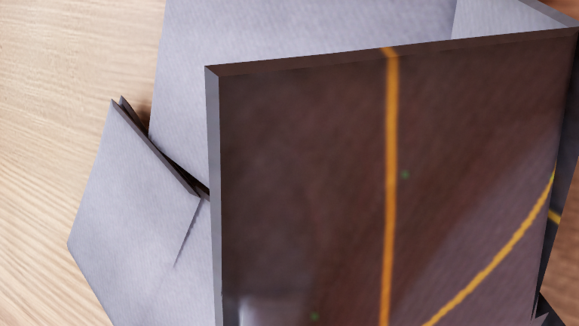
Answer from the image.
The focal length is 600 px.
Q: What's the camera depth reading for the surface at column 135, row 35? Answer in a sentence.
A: Measured from the camera, the surface at column 135, row 35 is 33.1 cm away.
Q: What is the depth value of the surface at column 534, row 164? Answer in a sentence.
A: The distance from the camera to the surface at column 534, row 164 is 12.0 cm.
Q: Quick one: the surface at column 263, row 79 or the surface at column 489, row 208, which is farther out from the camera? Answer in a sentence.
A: Looking at the surface at column 489, row 208 and the surface at column 263, row 79, the one further back is the surface at column 489, row 208.
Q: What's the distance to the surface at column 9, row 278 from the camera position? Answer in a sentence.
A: The surface at column 9, row 278 has a depth from the camera of 49.2 cm.
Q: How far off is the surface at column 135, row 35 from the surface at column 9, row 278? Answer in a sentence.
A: The distance of the surface at column 9, row 278 from the surface at column 135, row 35 is about 27.1 cm.
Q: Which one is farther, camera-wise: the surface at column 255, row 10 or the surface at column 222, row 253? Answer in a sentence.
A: For the surface at column 255, row 10 versus the surface at column 222, row 253, the deeper object is the surface at column 255, row 10.
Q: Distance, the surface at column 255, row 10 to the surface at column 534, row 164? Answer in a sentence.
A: The direct distance between the surface at column 255, row 10 and the surface at column 534, row 164 works out to 15.4 cm.
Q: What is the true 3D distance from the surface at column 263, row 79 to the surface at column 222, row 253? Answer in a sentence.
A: The straight-line distance between the surface at column 263, row 79 and the surface at column 222, row 253 is 2.4 cm.
